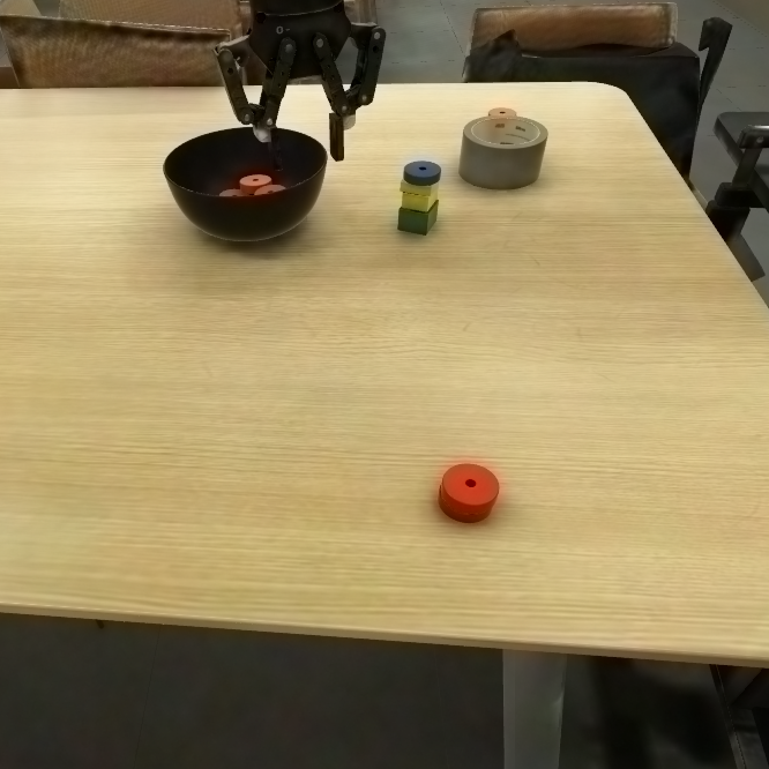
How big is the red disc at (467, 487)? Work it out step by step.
Actual size ≈ 3.7 cm
Edge pixels: (441, 483), (498, 493)
Size in the image = √((498 - 441)² + (493 - 483)²) = 58 px
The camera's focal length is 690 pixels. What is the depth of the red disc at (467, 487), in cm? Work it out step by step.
Depth = focal length × actual size / size in the image = 690 × 3.7 / 58 = 44.0 cm
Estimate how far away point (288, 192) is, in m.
0.668
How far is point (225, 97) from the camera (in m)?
1.040
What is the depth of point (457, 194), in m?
0.785
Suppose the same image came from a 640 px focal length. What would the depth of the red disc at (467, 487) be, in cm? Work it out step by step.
Depth = focal length × actual size / size in the image = 640 × 3.7 / 58 = 40.8 cm
